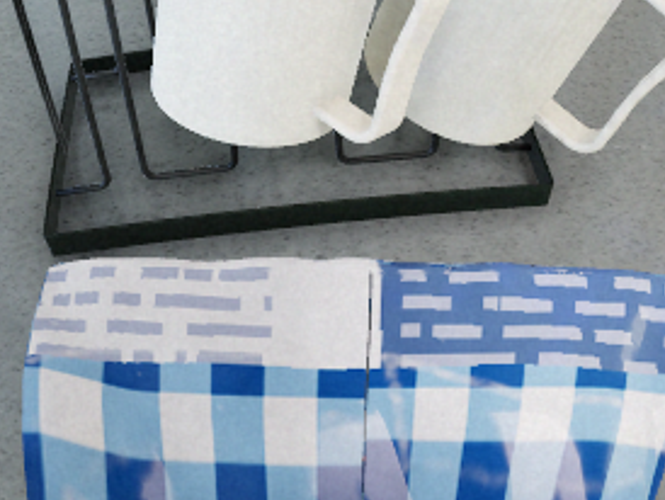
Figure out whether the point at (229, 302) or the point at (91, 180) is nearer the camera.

The point at (229, 302)

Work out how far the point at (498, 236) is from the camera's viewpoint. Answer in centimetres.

34.8 cm

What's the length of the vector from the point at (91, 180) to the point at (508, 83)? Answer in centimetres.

20.0 cm

